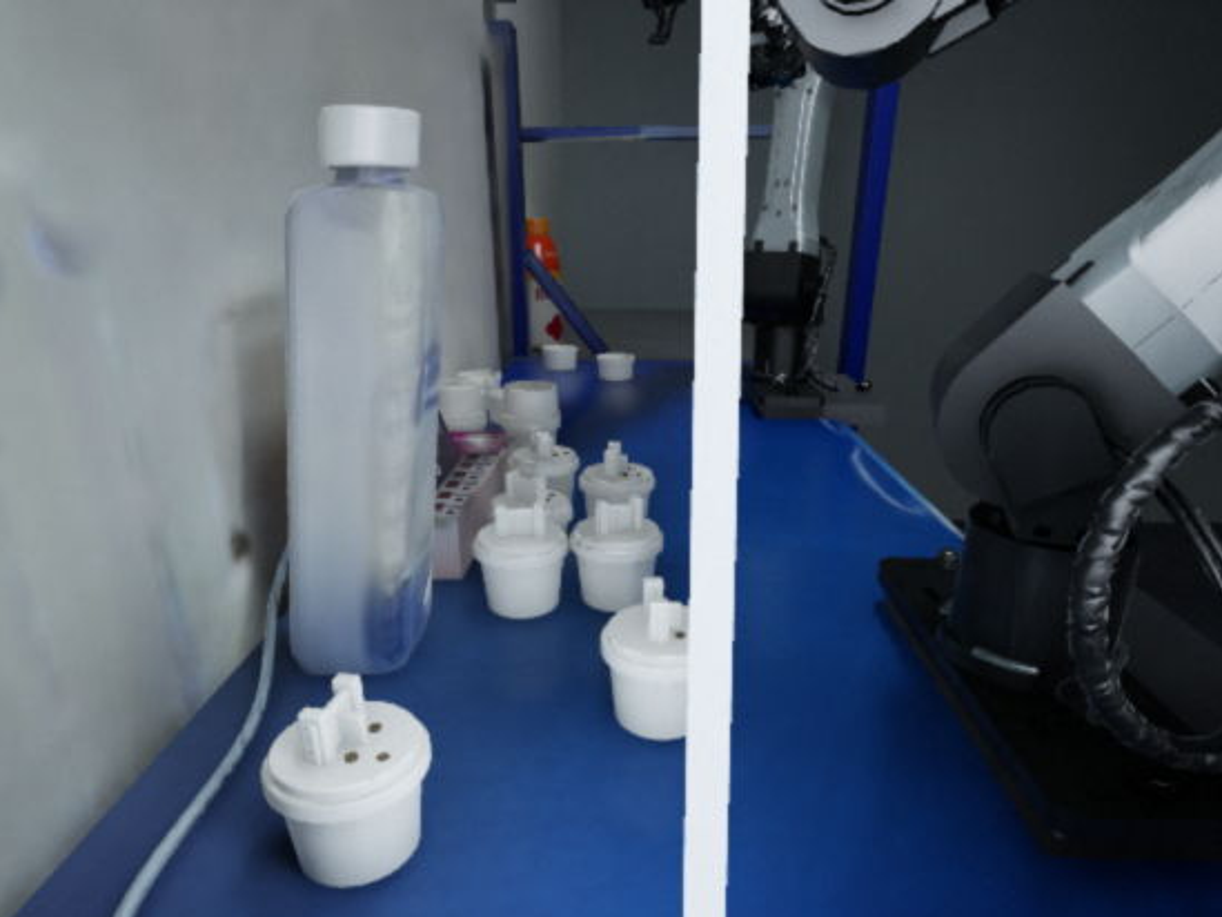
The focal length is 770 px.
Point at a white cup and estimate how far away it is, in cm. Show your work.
Position in the image: (521, 395)
Edge pixels: (503, 402), (558, 402)
Span in pixels = 558 - 503 = 55 px
Actual span ~ 4.6 cm
Distance from the camera = focal length * actual span / span in pixels = 770 * 4.6 / 55 = 64.4 cm
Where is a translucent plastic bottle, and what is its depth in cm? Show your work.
Position in the image: (350, 568)
Edge pixels: (363, 167), (363, 674)
Span in pixels = 674 - 167 = 507 px
Actual span ~ 21.2 cm
Distance from the camera = focal length * actual span / span in pixels = 770 * 21.2 / 507 = 32.2 cm
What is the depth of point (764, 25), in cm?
33.5
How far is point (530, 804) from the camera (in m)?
0.274
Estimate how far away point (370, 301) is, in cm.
30.2
